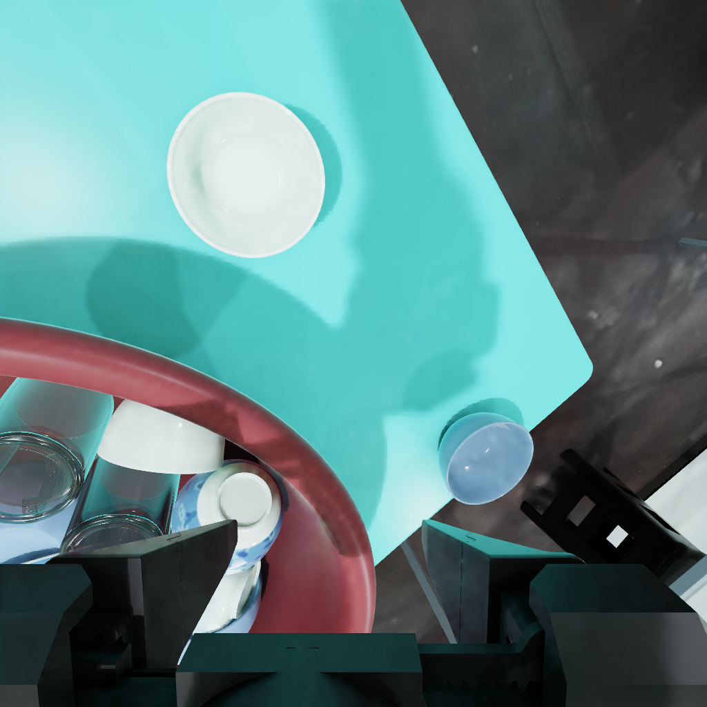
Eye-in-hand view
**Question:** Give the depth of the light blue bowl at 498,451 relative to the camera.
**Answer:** The light blue bowl at 498,451 sits about 45.4 centimetres away.

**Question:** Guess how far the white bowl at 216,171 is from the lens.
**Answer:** I'd estimate 26.2 centimetres.

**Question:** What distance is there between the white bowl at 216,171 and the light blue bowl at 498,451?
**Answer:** ~37.5 centimetres

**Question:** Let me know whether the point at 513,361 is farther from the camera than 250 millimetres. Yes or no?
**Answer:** Yes.

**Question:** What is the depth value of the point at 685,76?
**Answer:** About 112.8 centimetres from the camera.

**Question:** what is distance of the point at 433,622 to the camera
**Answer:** Depth: 174.0 centimetres.

